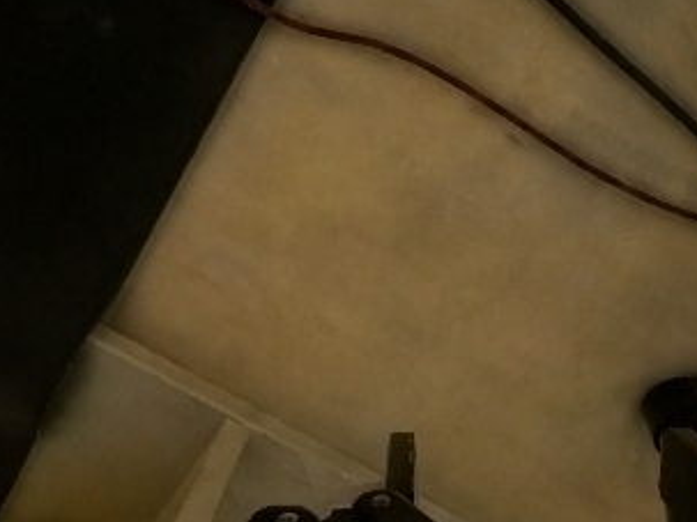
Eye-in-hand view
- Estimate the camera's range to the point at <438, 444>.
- 367 mm
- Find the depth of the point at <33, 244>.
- 344 mm
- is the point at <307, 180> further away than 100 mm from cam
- yes
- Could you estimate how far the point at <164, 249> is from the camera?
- 338 mm
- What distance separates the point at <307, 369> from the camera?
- 358 mm
